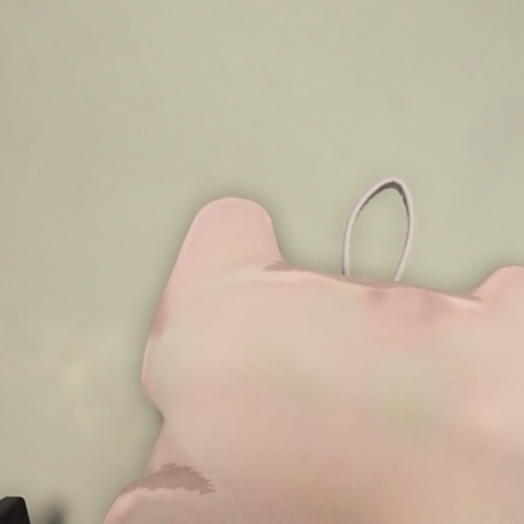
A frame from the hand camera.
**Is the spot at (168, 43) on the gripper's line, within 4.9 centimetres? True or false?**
False

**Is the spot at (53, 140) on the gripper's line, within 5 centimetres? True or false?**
False

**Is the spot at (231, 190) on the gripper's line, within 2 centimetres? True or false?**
False

